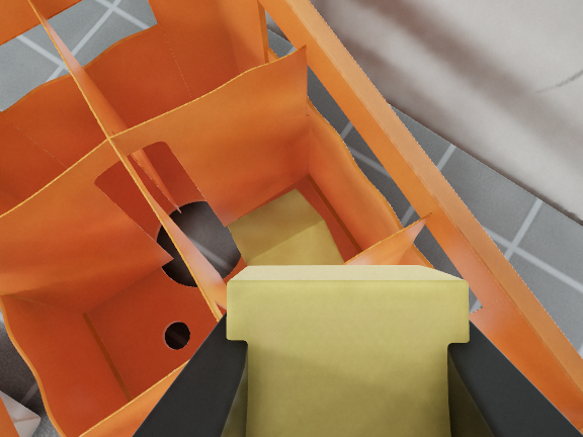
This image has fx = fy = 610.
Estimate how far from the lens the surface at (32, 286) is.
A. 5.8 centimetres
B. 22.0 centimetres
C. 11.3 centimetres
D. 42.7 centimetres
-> B
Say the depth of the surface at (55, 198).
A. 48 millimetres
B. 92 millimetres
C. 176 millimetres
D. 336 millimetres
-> C
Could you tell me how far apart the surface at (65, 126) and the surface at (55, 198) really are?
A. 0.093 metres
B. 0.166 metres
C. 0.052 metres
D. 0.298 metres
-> A
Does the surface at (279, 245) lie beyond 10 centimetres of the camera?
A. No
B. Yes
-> B
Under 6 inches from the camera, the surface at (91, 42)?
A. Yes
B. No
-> B
